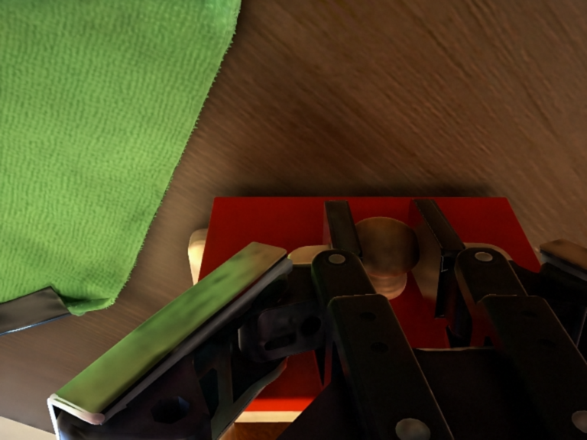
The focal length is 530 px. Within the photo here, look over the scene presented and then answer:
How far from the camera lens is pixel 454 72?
0.606 ft

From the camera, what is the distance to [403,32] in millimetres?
175

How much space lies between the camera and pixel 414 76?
0.609ft

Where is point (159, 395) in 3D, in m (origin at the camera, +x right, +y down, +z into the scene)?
(-0.022, 0.028, 0.087)

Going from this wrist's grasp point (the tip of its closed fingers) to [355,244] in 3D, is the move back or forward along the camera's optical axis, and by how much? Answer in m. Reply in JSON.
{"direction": "back", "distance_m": 0.033}

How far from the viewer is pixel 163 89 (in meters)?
0.187

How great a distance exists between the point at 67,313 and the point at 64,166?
86mm

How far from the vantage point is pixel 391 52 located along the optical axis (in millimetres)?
180

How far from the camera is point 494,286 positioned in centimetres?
11.7

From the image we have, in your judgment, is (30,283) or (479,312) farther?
(30,283)

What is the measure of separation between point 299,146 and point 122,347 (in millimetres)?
128

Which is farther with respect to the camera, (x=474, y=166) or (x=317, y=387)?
(x=474, y=166)

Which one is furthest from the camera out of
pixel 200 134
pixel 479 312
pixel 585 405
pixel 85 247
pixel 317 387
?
pixel 85 247

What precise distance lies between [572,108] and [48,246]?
222mm

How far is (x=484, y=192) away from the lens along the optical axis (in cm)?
22.1

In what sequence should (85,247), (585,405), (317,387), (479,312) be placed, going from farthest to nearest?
(85,247) > (317,387) > (479,312) > (585,405)

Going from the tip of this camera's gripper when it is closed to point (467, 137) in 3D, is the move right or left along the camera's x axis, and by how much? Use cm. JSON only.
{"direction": "right", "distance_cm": 3.9}

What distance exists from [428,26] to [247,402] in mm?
129

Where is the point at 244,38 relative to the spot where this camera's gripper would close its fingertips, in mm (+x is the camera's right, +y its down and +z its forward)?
(-43, -62, 2)

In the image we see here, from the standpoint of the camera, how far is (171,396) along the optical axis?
8.6cm

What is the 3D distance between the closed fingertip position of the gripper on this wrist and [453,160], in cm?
5.7

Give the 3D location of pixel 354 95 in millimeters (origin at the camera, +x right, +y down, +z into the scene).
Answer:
(22, -45, 190)

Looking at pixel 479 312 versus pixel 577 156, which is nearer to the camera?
pixel 479 312

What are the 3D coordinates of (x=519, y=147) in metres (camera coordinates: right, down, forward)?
(0.087, -0.028, 0.206)

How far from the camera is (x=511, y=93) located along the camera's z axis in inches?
7.50

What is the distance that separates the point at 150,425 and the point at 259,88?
0.133 meters

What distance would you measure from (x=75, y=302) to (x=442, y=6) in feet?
0.692
